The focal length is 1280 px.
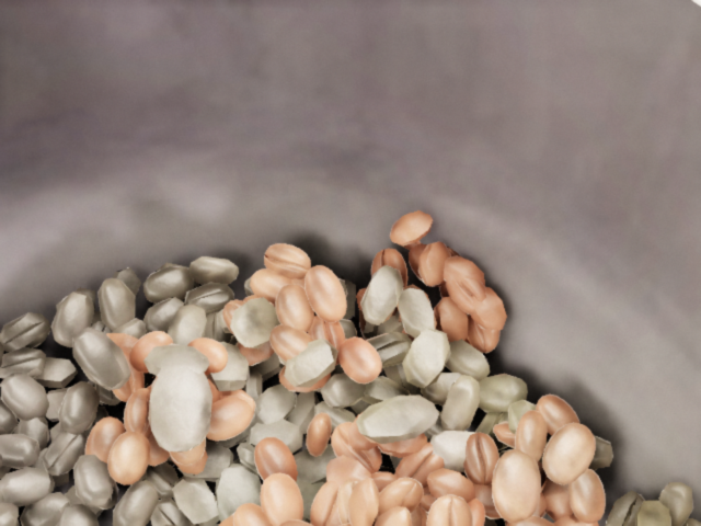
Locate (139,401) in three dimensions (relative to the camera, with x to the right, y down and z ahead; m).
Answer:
(-0.041, 0.027, 0.251)

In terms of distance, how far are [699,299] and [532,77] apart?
0.052m

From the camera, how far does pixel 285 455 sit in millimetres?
248

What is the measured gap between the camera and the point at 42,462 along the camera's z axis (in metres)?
0.257

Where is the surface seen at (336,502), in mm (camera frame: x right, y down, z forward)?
(-3, 45, 241)

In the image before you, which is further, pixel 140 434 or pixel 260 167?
pixel 260 167

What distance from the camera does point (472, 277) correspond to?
0.854ft

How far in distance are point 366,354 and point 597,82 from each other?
0.073 m

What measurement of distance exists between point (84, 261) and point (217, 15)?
0.070 metres

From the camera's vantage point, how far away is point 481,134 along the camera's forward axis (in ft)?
0.800

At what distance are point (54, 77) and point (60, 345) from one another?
60 mm

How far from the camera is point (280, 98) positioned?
0.835 ft

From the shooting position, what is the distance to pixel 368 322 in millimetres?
263

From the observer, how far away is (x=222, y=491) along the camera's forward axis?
251 millimetres

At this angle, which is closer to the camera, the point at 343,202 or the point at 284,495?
the point at 284,495

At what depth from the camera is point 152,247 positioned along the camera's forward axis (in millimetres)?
275

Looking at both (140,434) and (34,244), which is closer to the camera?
(140,434)
